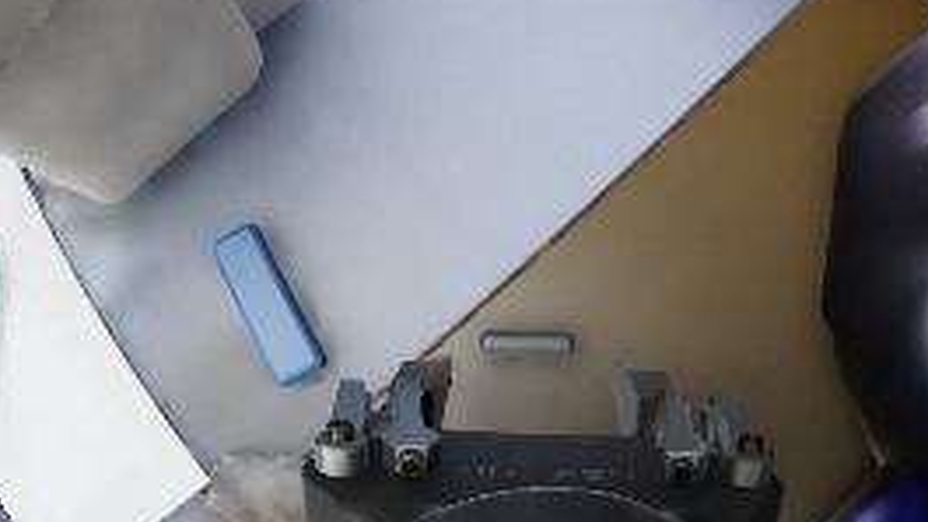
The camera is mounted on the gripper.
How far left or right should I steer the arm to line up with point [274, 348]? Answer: left: 100 mm
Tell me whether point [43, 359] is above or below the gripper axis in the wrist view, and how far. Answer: down: 15 mm
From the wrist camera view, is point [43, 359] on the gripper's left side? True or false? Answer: true
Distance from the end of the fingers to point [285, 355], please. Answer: 96 mm
